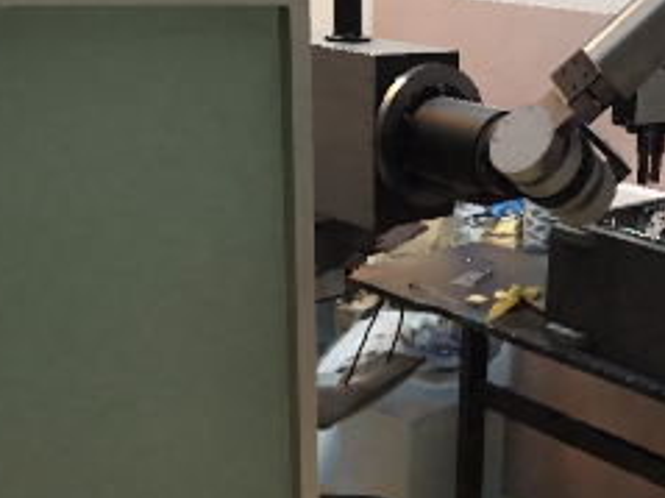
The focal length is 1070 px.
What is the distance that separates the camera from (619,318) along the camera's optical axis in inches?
64.58

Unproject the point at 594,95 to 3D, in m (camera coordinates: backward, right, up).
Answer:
(-1.323, 0.326, 0.193)

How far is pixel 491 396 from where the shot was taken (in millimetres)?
2282

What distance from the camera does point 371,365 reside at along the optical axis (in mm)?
2377

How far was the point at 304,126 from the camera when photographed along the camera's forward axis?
3.759ft

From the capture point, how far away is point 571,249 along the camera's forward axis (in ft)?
5.591

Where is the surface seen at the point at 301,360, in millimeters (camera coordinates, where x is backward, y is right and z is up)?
(-1210, -32, -124)

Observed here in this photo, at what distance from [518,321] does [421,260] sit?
408mm

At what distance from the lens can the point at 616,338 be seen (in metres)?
1.651

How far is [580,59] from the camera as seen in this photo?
1.298 m

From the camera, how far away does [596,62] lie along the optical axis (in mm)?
1266

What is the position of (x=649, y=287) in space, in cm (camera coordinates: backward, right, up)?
(-157.9, 48.1, -5.7)

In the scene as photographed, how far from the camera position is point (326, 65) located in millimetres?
1610
